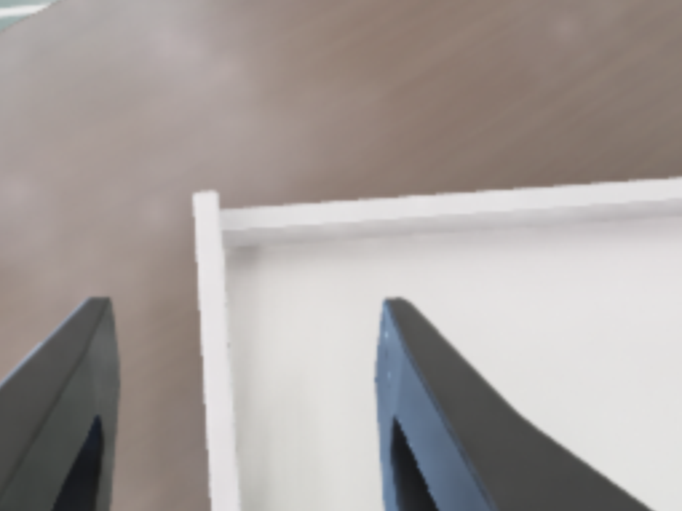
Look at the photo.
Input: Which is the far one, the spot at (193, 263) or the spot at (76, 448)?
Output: Between the spot at (193, 263) and the spot at (76, 448), the greater distance from the camera belongs to the spot at (193, 263).
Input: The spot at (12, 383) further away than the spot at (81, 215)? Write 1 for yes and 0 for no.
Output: 0
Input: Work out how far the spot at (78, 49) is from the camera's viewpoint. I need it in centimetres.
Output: From the lens, the spot at (78, 49) is about 26.6 cm away.
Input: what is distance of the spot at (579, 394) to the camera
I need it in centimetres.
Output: In this image, the depth of the spot at (579, 394) is roughly 17.0 cm.
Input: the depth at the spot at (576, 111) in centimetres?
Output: The spot at (576, 111) lies at roughly 27.2 cm from the camera.
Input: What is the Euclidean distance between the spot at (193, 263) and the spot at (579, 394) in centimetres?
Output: The 3D distance between the spot at (193, 263) and the spot at (579, 394) comes to 11.3 cm.
